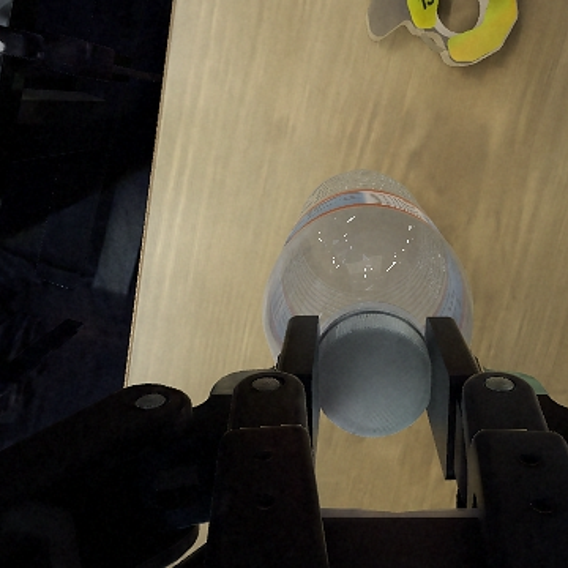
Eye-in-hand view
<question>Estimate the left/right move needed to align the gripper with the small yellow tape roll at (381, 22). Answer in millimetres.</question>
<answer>right 11 millimetres</answer>
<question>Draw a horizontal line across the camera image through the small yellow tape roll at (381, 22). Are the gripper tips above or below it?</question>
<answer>below</answer>
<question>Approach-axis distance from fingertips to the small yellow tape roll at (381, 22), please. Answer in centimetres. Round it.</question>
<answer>19 centimetres</answer>
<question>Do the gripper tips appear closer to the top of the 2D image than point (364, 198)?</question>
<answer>no</answer>
